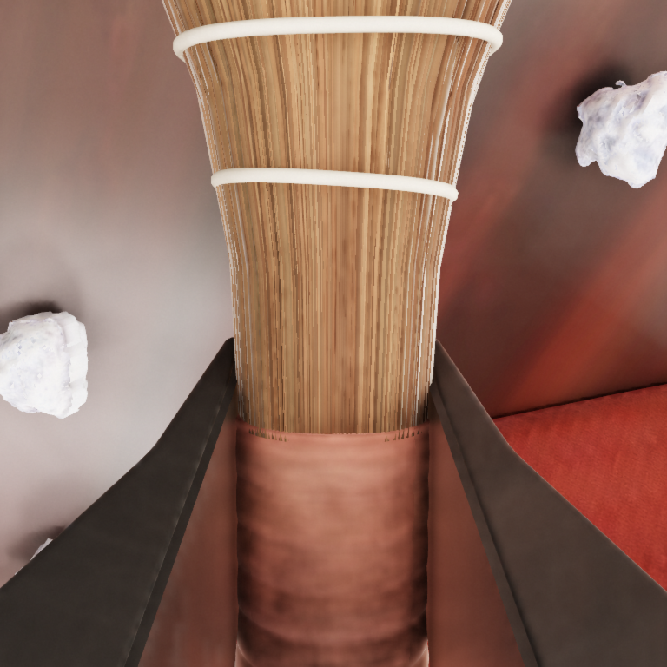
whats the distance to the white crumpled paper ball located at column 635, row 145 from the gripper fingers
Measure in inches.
9.7 inches

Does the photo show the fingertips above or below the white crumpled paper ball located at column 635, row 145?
below

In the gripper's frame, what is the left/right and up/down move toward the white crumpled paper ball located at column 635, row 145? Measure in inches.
right by 4.8 inches; down by 0.5 inches

